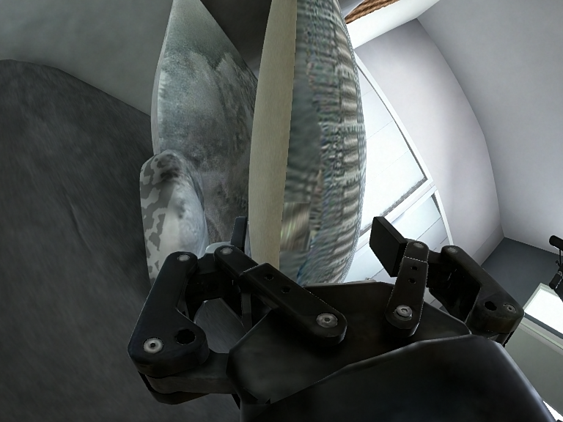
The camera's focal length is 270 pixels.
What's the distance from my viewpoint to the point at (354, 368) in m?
0.040 metres

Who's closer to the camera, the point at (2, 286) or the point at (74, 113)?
the point at (2, 286)

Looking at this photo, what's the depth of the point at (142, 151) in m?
0.356 metres

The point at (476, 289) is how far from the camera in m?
0.090 metres

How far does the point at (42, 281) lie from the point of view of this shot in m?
0.100 metres

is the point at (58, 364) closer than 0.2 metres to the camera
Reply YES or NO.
YES

